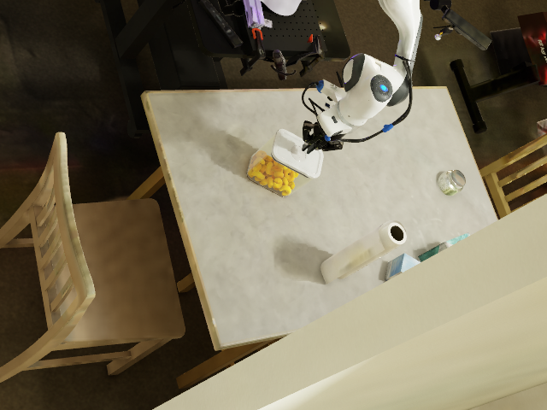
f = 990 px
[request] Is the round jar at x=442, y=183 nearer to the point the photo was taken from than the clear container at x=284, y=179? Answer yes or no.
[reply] no
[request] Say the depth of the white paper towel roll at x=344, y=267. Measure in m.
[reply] 2.79 m
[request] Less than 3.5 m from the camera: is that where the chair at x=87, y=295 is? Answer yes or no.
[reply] yes
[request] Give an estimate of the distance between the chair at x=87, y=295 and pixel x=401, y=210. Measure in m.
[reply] 1.20 m
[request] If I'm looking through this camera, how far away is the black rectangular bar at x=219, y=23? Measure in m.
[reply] 3.07 m
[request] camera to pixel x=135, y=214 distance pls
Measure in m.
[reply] 2.98 m
